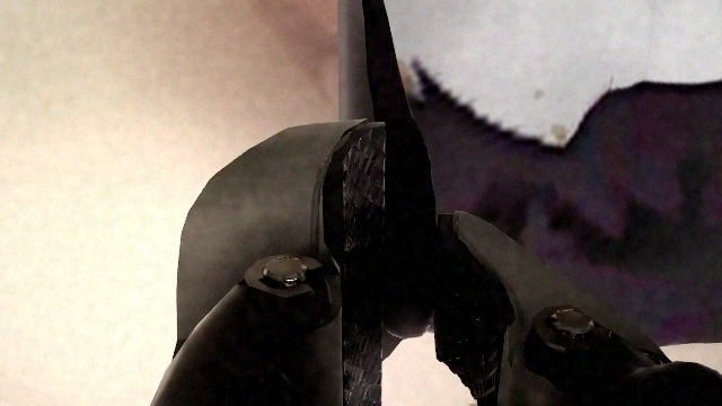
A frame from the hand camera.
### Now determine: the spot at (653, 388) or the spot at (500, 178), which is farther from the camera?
the spot at (500, 178)

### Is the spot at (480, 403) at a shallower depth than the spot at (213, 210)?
no

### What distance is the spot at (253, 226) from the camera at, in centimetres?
10.0 cm

